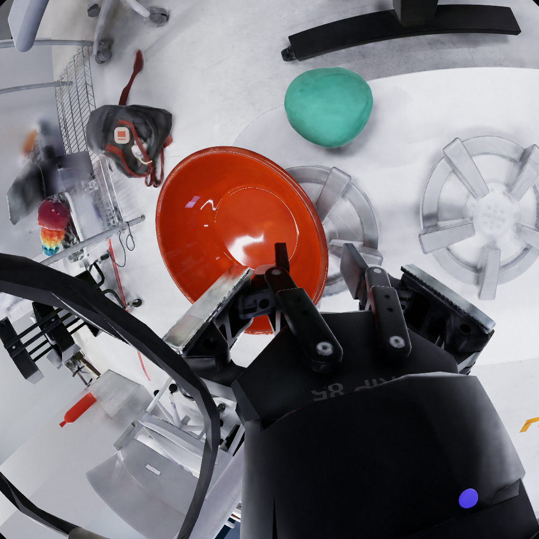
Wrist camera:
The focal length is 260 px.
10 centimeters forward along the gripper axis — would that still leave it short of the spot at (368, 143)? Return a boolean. False
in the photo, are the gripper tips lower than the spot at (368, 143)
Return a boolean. True.
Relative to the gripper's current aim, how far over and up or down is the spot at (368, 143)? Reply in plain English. Needs 5.3 centimeters right and 7.5 centimeters up to point at the spot at (368, 143).
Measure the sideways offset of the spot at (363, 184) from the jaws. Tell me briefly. I'd say 5.1 centimeters right.
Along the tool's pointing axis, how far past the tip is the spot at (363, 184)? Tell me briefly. About 5.6 centimeters along the axis.
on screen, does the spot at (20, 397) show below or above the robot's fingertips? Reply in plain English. The spot at (20, 397) appears below the robot's fingertips in the frame.
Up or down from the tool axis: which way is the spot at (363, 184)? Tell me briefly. Move the gripper up.
